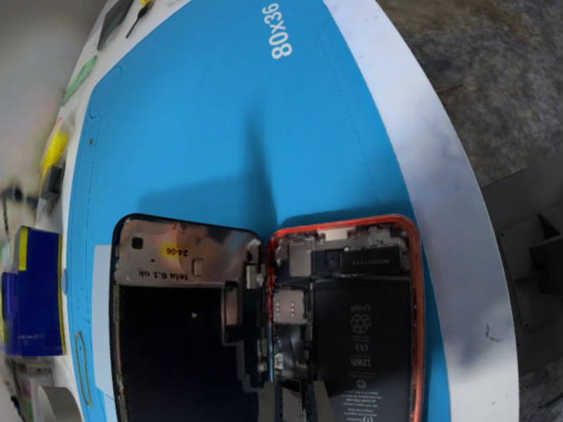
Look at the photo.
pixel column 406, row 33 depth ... 108.6 centimeters
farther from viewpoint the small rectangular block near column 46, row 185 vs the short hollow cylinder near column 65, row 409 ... the small rectangular block
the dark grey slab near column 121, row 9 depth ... 44.1 centimeters
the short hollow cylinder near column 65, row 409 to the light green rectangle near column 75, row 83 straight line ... 59.5 centimeters
